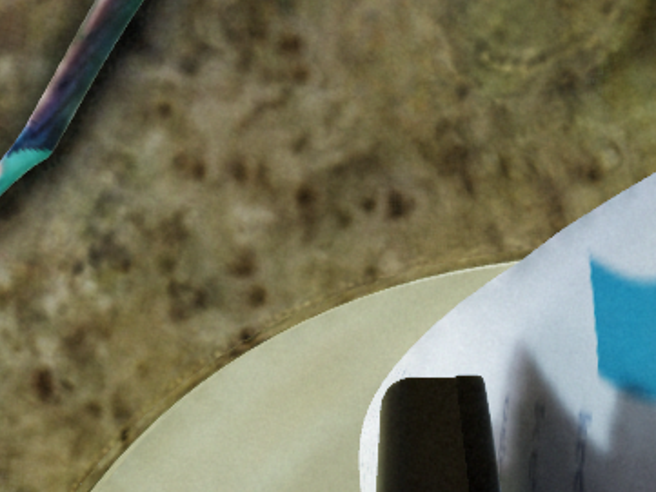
Where along the depth axis is the surface at (515, 304), counting from the camera (centimetres)? Format: JSON
Answer: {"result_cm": 8.4}
How far back from the lens is the surface at (627, 108) (centimetres)? Format: JSON
Answer: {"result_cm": 30.4}
Report the depth value at the surface at (606, 378). In centimetres, please. Format: JSON
Answer: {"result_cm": 6.2}
Camera-to-surface at (262, 258) range (centimetres)? Format: JSON
Answer: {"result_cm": 30.7}
